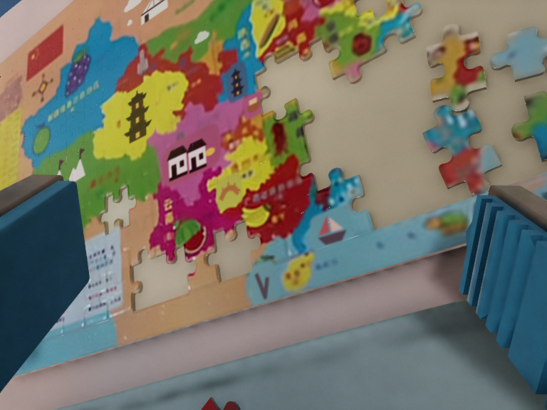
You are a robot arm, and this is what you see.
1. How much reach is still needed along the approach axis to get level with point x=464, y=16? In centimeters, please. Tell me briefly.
Roughly 12.8 cm ahead of the tips.
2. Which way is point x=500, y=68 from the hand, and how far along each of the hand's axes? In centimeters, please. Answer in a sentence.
The fingertips need to go 8.8 cm right, 2.6 cm up and 10.5 cm forward.
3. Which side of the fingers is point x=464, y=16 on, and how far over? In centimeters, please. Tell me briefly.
For point x=464, y=16: 8.0 cm right.
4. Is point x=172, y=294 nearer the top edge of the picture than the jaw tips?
No.
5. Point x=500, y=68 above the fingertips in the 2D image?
Yes.
